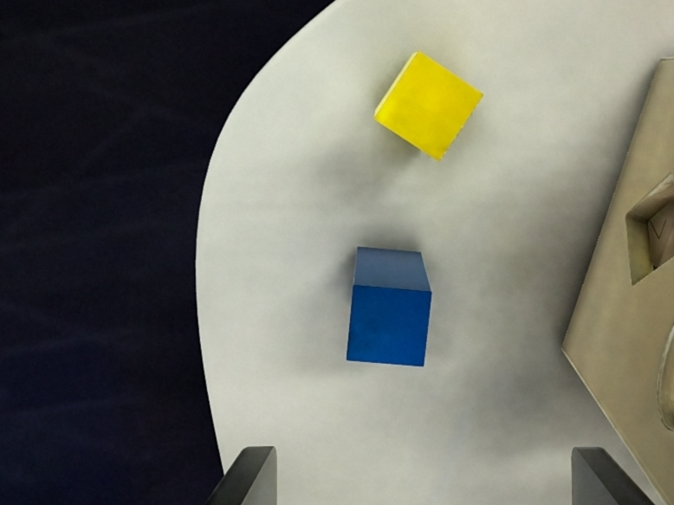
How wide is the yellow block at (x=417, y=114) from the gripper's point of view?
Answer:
30 mm
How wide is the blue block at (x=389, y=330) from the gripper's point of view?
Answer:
29 mm
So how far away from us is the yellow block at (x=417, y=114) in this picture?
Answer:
238 mm
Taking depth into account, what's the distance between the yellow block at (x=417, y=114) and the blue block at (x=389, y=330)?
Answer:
80 mm
